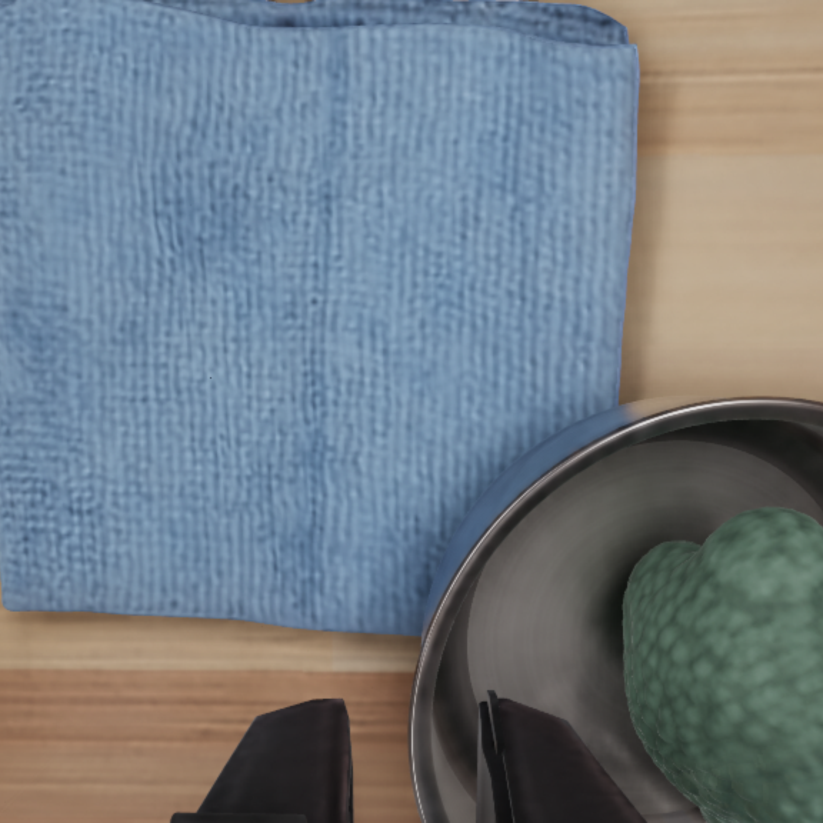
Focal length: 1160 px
Operator: Should the end effector go left or right so it's aligned with the green toy broccoli? Format: JSON
Robot: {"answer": "right"}
Operator: Please report the left/right offset of the point at (156, 733) from the gripper. (Unit: m) Roughly is fine. Format: JSON Count right as positive.
Robot: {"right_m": -0.05}
Operator: Describe the move, relative to the hand, that would put the fingertips at the point at (360, 232). (Unit: m) Roughly is fine. Format: JSON Count right and down and forward as positive.
Robot: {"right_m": -0.01, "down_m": -0.07, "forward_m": 0.05}
